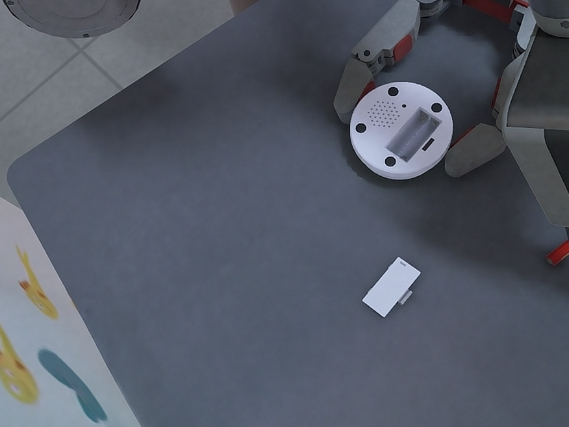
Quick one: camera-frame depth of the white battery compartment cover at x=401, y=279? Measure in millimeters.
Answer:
527
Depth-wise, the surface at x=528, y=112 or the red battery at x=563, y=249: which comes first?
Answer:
surface at x=528, y=112
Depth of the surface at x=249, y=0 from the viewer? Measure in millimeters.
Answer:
758
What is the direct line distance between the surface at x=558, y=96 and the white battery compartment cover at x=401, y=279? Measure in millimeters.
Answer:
277
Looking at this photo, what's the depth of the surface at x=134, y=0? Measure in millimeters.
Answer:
344
